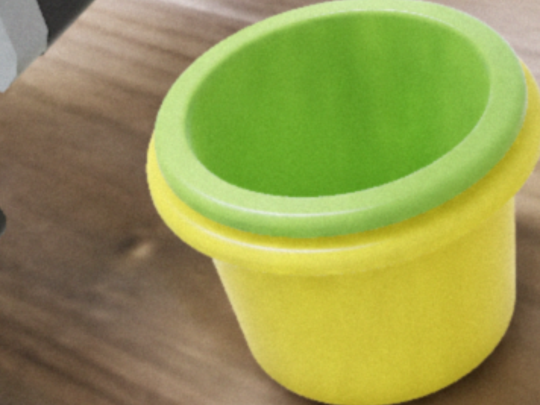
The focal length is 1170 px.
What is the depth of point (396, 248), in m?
0.141
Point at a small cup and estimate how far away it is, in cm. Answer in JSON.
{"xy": [266, 122], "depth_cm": 17.8}
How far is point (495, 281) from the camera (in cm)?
16.4
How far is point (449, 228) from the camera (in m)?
0.142
